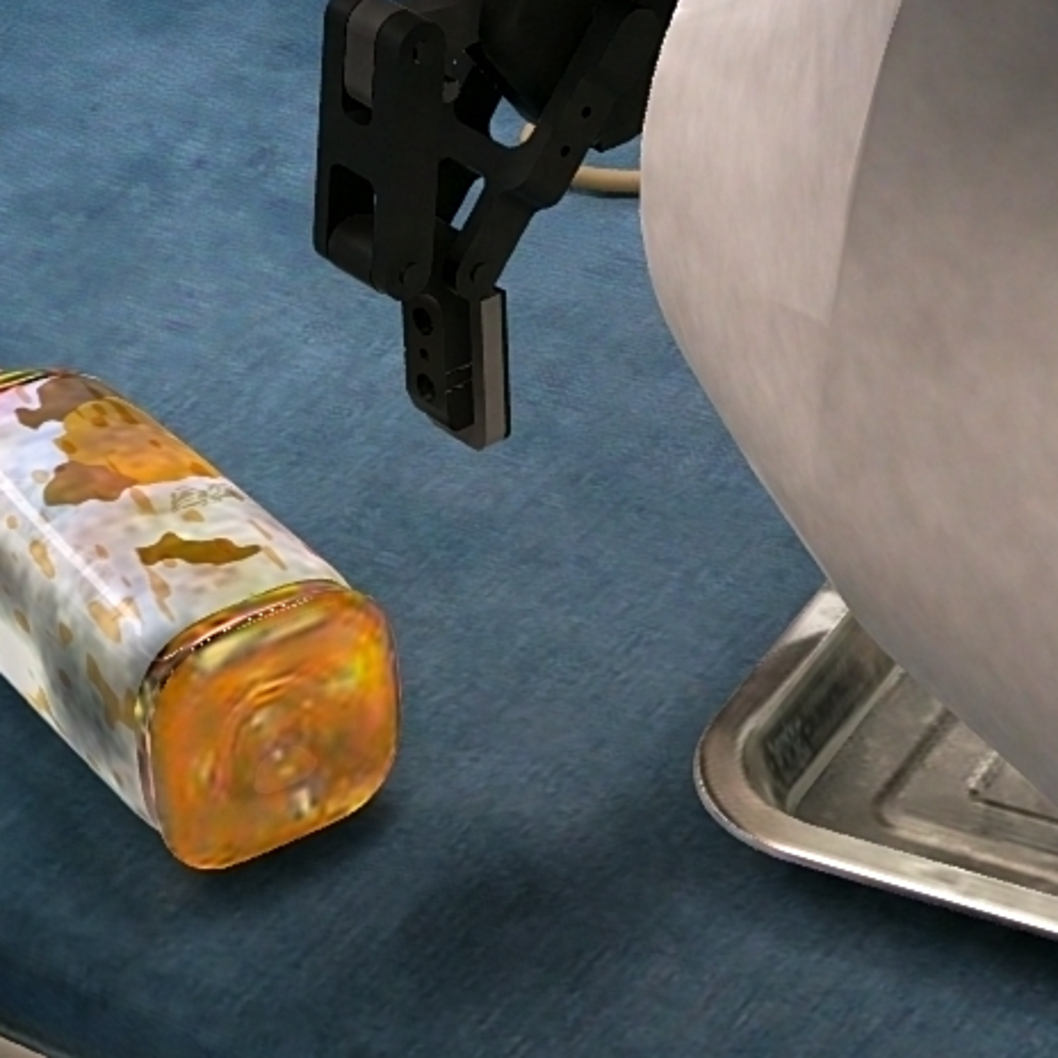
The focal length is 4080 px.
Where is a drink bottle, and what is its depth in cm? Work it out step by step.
Location: (181, 607)
Endpoints: (34, 708), (251, 499)
Apparent span = sqrt((251 - 34)**2 + (708 - 499)**2) = 301 px
True span ~ 6.9 cm
Distance = focal length * true span / apparent span = 4080 * 6.9 / 301 = 93.5 cm
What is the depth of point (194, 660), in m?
0.872
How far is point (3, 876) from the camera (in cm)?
90.6
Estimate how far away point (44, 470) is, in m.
0.933
